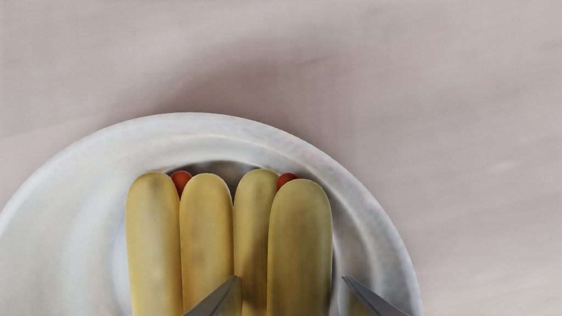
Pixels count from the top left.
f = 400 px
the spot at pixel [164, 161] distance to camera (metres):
0.121
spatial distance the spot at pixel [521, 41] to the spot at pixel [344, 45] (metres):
0.059
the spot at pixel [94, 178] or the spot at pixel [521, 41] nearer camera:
spot at pixel [94, 178]
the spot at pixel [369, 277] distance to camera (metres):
0.119
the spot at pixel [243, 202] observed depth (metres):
0.119
